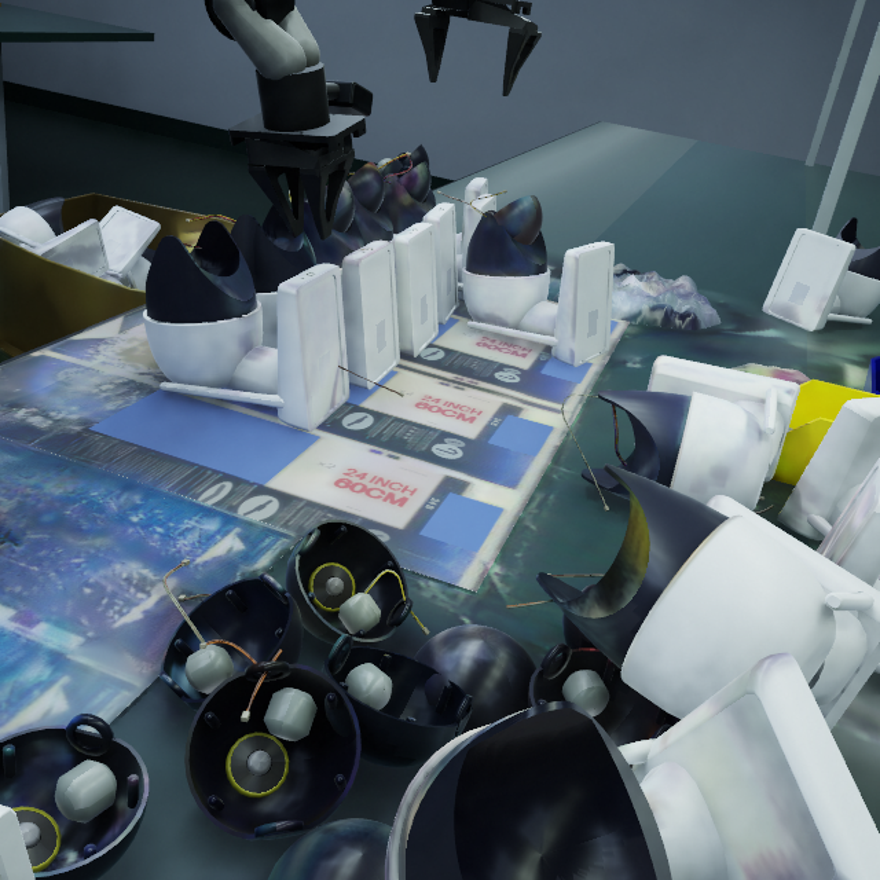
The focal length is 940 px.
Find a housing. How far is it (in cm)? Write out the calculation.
Pixel: (212, 305)
Opposite edges: (146, 293), (346, 349)
Size in the image = sqrt((346 - 146)^2 + (349 - 293)^2) = 208 px
Actual size ≈ 20.1 cm
Depth = focal length * actual size / size in the image = 940 * 20.1 / 208 = 90.8 cm
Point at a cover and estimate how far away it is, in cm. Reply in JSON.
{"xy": [283, 750], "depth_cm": 52.1}
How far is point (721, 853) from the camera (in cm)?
43.2
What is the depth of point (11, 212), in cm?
167.7
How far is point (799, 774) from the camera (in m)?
0.381
